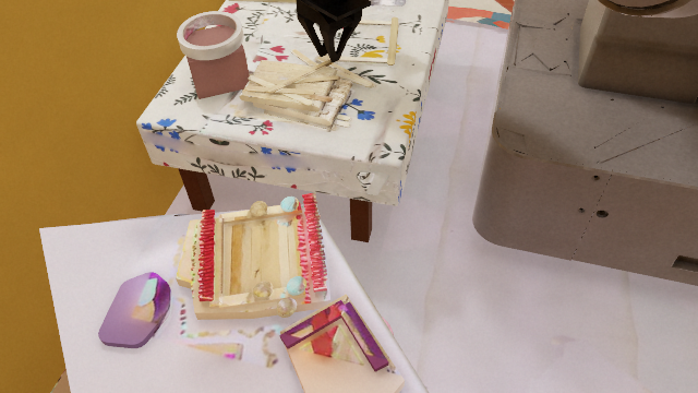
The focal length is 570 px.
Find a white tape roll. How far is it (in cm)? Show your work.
Location: (216, 15)
Opposite edges: (178, 41), (243, 29)
Size in pixels = sqrt((243 - 178)^2 + (41 - 29)^2) = 66 px
Actual size: about 9.3 cm
Distance = focal length * actual size / size in pixels = 570 * 9.3 / 66 = 80.3 cm
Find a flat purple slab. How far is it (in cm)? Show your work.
Location: (136, 297)
Opposite edges: (121, 347), (158, 274)
Size in pixels = sqrt((158 - 121)^2 + (347 - 274)^2) = 82 px
Actual size: about 7.9 cm
Distance = focal length * actual size / size in pixels = 570 * 7.9 / 82 = 54.9 cm
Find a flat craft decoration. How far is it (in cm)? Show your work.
Location: (312, 343)
Opposite edges: (300, 383), (377, 340)
Size in pixels = sqrt((377 - 300)^2 + (383 - 340)^2) = 88 px
Actual size: about 7.7 cm
Distance = focal length * actual size / size in pixels = 570 * 7.7 / 88 = 49.9 cm
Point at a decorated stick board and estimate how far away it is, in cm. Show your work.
Location: (252, 263)
Opposite edges: (176, 273), (325, 251)
Size in pixels = sqrt((325 - 176)^2 + (273 - 251)^2) = 151 px
Actual size: about 15.0 cm
Distance = focal length * actual size / size in pixels = 570 * 15.0 / 151 = 56.6 cm
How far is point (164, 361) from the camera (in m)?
0.524
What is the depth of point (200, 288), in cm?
54.6
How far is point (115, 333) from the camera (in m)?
0.535
